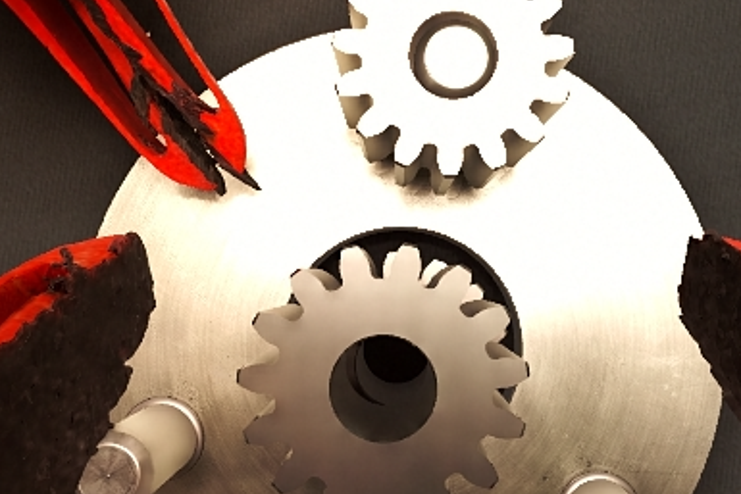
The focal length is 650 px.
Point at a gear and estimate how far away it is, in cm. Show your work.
Location: (460, 395)
Edges: (264, 394), (513, 385)
Apparent size = sqrt((513 - 264)^2 + (394 - 385)^2) = 249 px
Actual size: about 3.6 cm
Depth = focal length * actual size / apparent size = 650 * 3.6 / 249 = 9.4 cm
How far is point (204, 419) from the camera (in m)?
0.136
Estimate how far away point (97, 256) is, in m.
0.072
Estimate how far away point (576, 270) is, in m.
0.137
